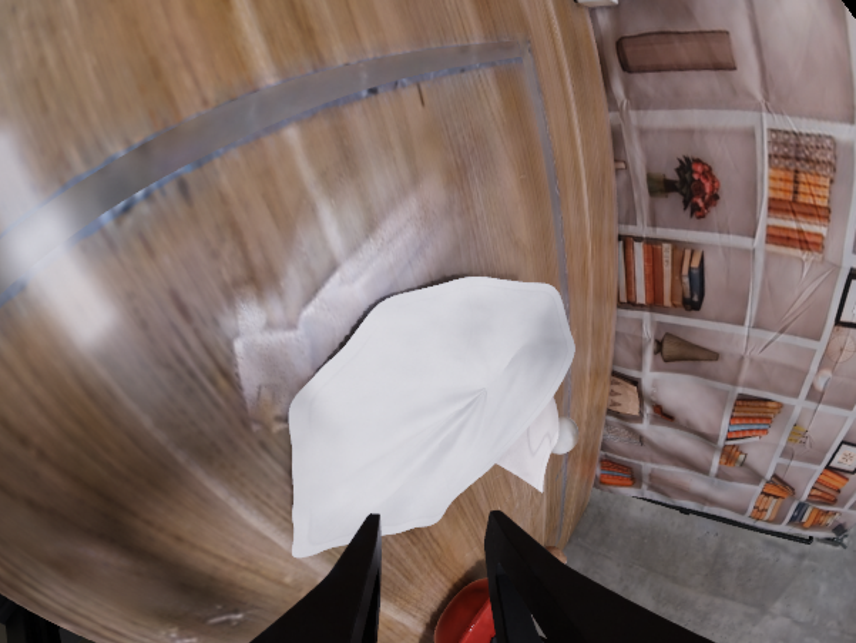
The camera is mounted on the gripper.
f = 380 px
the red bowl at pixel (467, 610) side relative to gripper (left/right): right
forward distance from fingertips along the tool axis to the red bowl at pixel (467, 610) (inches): 6.3
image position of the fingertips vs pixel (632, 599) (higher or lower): higher
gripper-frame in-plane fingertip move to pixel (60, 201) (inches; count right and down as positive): [-4.5, -3.8]
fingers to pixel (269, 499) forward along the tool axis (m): 0.059
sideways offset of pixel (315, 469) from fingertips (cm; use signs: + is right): -5.2
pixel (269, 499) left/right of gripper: left
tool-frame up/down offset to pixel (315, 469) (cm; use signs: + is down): 3.8
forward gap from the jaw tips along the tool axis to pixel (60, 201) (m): 0.014
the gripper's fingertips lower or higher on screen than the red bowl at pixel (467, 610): higher
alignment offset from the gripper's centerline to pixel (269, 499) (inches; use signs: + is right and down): [-2.9, 1.8]
